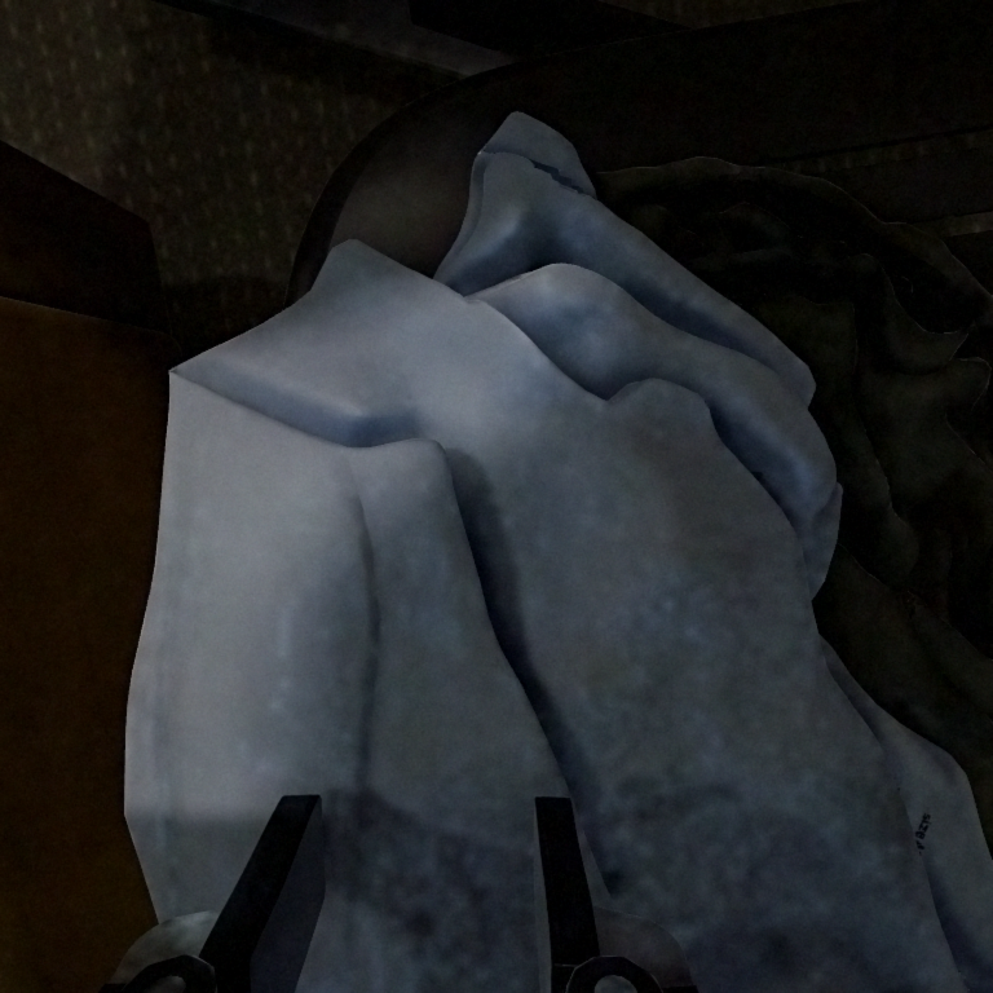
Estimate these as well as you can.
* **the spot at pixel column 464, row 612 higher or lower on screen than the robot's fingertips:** higher
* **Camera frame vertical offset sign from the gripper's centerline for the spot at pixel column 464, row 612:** up
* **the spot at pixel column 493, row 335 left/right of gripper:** right
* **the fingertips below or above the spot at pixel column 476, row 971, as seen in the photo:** above
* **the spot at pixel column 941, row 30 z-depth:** 8.1 inches
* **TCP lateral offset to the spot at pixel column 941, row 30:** right 6.0 inches
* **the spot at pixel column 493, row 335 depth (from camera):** 5.7 inches
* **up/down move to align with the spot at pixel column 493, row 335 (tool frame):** up 3.7 inches
